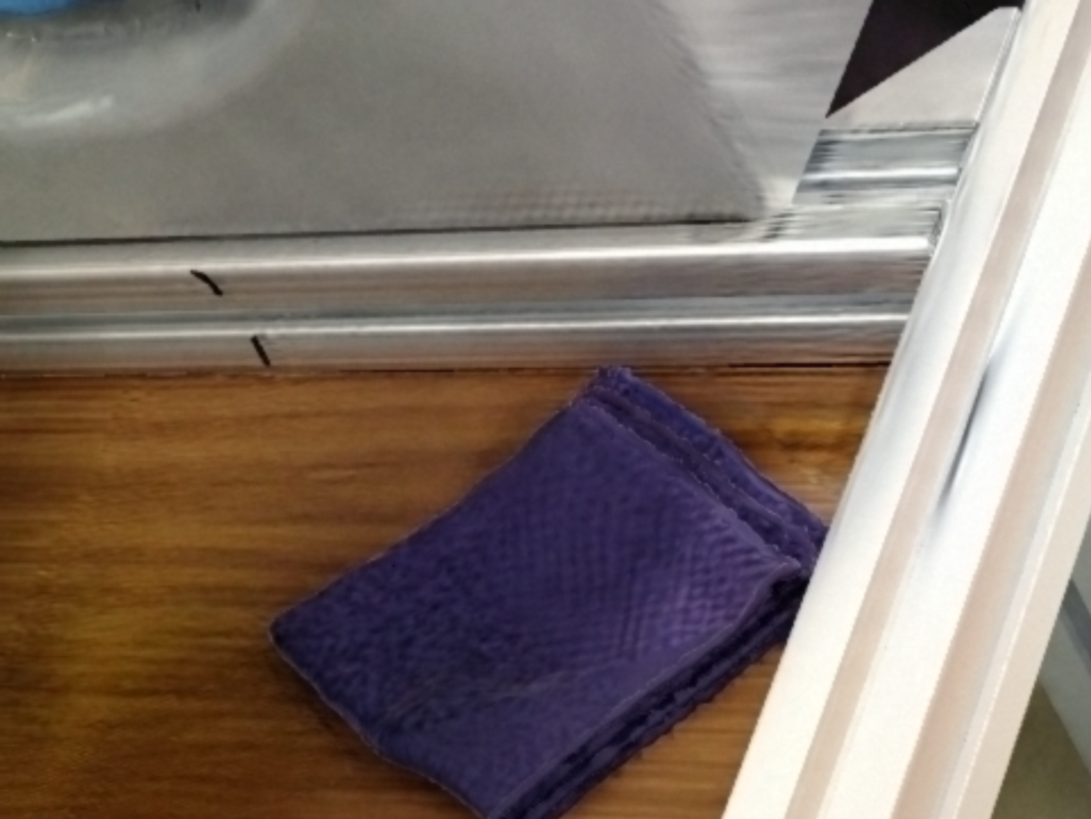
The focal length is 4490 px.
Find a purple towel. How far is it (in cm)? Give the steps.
Position in the image: (502, 597)
Edges: (374, 751), (747, 460)
Size in the image = √((747 - 374)² + (751 - 460)²) = 473 px
True size ≈ 10.9 cm
Distance from the camera = focal length × true size / size in the image = 4490 × 10.9 / 473 = 103.5 cm
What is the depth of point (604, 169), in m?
1.043
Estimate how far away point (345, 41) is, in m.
1.036
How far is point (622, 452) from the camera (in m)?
1.050
